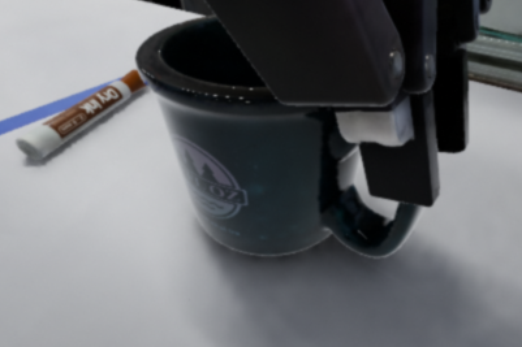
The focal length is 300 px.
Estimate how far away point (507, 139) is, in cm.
23.7
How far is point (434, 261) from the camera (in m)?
0.153
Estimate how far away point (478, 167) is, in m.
0.211
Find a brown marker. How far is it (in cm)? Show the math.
Location: (107, 98)
Edge pixels: (23, 151), (129, 88)
Size in the image = √((129 − 23)² + (151 − 88)²) = 123 px
Physical size ≈ 9.2 cm
Depth = focal length × physical size ÷ size in the image = 300 × 9.2 ÷ 123 = 22.4 cm
